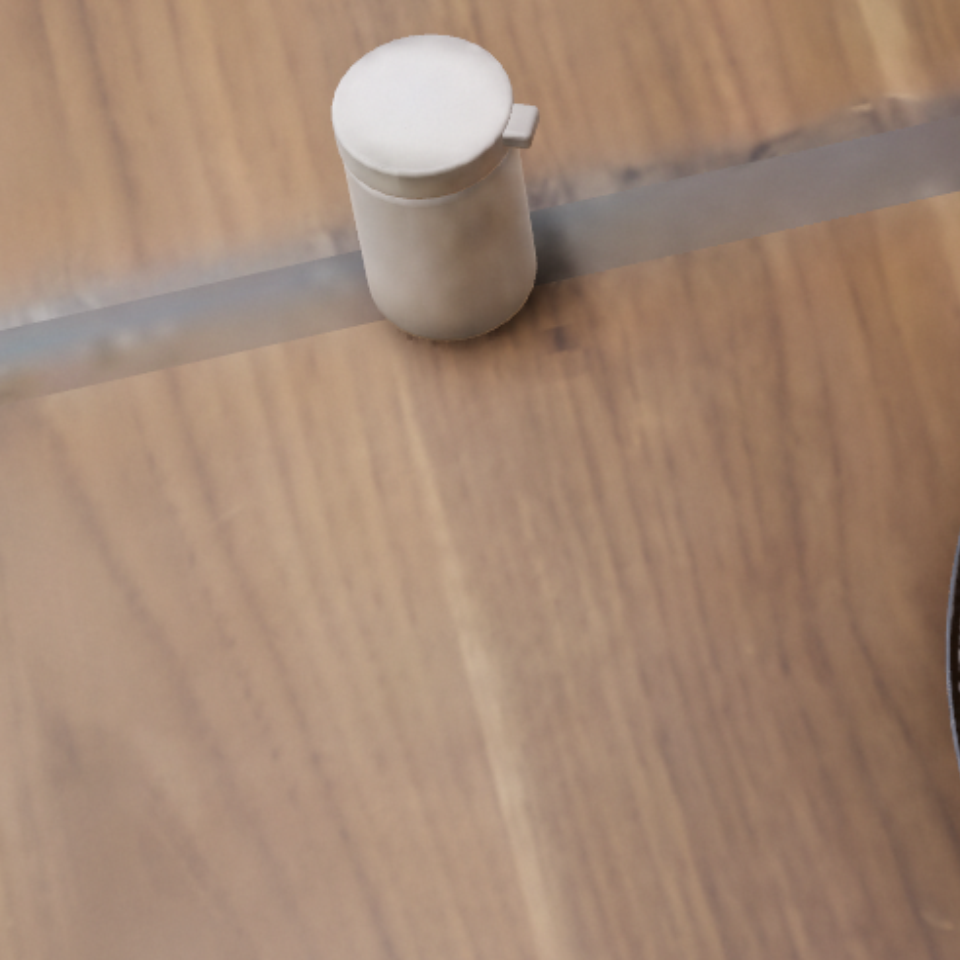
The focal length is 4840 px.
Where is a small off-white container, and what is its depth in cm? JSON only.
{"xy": [425, 264], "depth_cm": 89.8}
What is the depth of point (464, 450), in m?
0.905
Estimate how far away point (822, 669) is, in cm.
86.8
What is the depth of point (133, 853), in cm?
86.5
